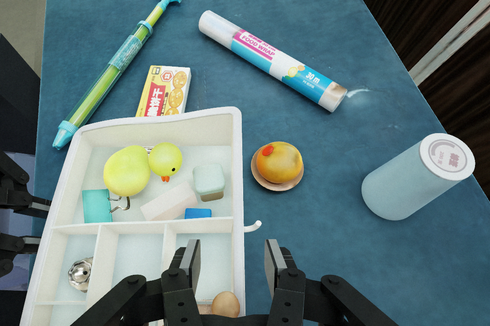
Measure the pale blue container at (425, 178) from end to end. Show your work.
Real size ≈ 15.0 cm
Edge pixels: (368, 207), (466, 144)
Size in pixels = √((466 − 368)² + (207 − 144)²) = 117 px
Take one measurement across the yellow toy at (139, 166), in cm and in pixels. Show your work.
Real size ≈ 6.9 cm
Edge pixels: (103, 180), (180, 152)
Size in pixels = √((180 − 103)² + (180 − 152)²) = 82 px
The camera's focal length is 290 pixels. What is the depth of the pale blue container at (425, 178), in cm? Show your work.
Distance from the camera = focal length × real size / size in pixels = 290 × 15.0 / 117 = 37.2 cm
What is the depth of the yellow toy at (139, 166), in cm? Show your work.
Distance from the camera = focal length × real size / size in pixels = 290 × 6.9 / 82 = 24.4 cm
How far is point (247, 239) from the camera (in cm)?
43.0
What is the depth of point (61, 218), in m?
0.238
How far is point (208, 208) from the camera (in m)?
0.257
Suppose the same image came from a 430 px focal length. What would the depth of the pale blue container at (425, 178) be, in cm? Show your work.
Distance from the camera = focal length × real size / size in pixels = 430 × 15.0 / 117 = 55.1 cm
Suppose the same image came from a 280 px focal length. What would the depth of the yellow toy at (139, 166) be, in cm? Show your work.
Distance from the camera = focal length × real size / size in pixels = 280 × 6.9 / 82 = 23.6 cm
